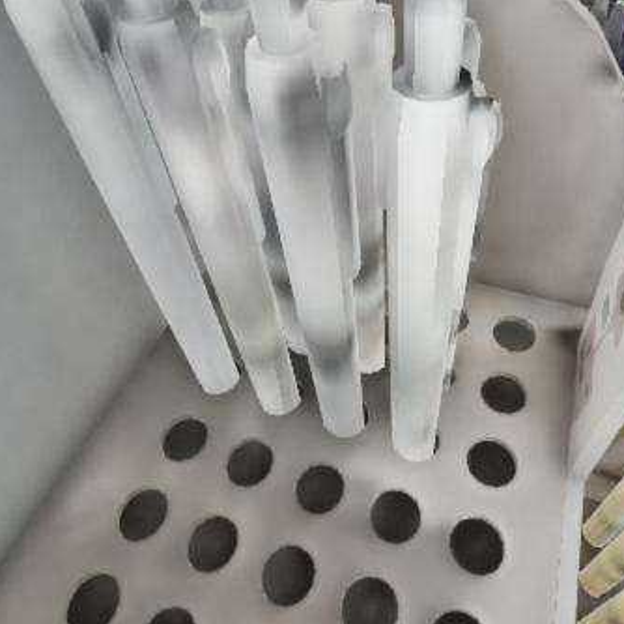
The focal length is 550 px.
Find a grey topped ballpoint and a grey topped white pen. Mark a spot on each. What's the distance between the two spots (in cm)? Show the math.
Grey topped ballpoint: at (124, 159), depth ~ 9.6 cm
Grey topped white pen: at (426, 269), depth ~ 8.4 cm
Difference in the image plane ~ 5.5 cm
Depth difference = 9.6 - 8.4 = 1.2 cm
Distance = sqrt(difference in the image plane**2 + depth difference**2) = sqrt(5.5**2 + 1.2**2) = 5.6 cm
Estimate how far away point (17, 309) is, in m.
0.119
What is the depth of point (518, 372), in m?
0.154
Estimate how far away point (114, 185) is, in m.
0.099
